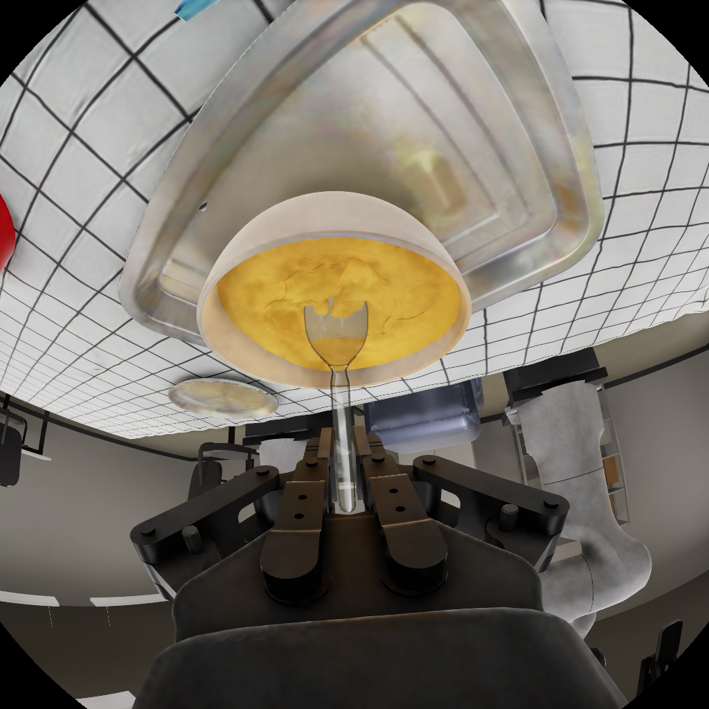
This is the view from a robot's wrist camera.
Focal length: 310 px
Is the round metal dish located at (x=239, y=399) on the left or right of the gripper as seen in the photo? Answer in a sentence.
To grasp the round metal dish, the jaws have to slide left.
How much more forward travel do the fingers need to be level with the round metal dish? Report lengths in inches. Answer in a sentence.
The gripper's remaining advance to be level with the round metal dish is 8.4 inches.
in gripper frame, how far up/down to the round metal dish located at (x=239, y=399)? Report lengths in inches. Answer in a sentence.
The TCP, moving up or down in the gripper frame to center on the round metal dish located at (x=239, y=399), needs to go 1.4 inches down.
